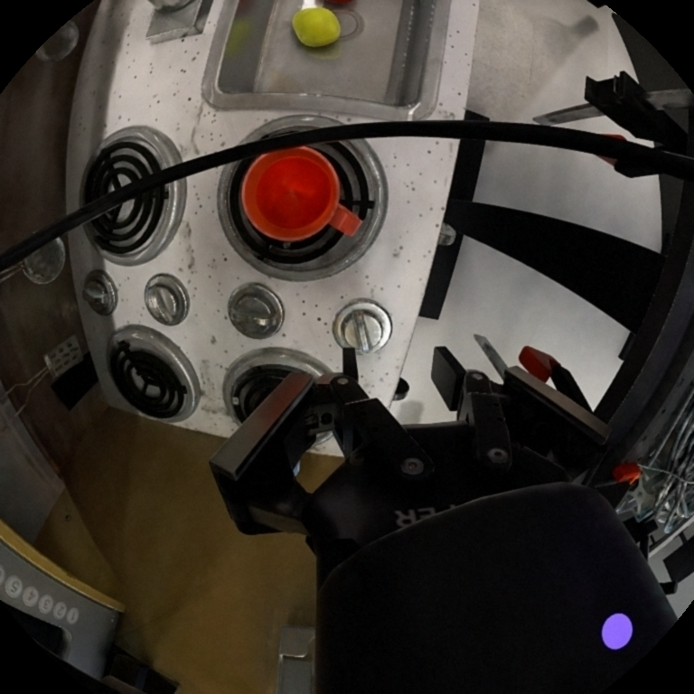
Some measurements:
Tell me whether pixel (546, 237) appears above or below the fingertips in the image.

above

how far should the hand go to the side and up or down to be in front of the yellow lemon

5.1 centimeters left, 26.9 centimeters up

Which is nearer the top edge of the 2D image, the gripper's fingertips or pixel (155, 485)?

the gripper's fingertips

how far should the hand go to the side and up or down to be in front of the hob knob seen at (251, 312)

10.6 centimeters left, 0.5 centimeters up

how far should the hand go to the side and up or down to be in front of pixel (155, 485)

23.8 centimeters left, 16.8 centimeters down

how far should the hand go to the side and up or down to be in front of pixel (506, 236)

23.2 centimeters right, 7.5 centimeters up

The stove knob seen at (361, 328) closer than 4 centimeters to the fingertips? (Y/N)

N

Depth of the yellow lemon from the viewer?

14.8 centimeters

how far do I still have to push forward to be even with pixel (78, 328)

9.7 centimeters

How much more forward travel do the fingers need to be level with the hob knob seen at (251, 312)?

8.1 centimeters

